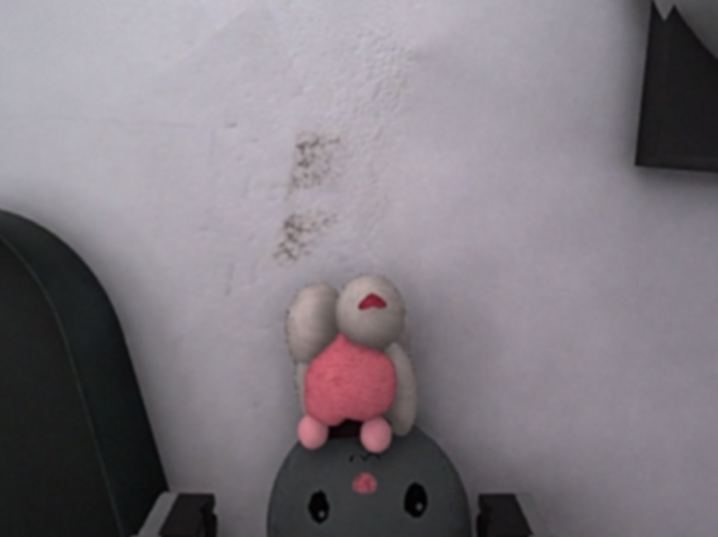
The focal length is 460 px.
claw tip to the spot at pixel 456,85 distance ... 14.9 cm.
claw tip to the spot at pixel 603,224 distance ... 12.9 cm.
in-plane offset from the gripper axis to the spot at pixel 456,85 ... Right 4.0 cm, then up 12.6 cm.
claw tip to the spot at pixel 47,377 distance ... 12.8 cm.
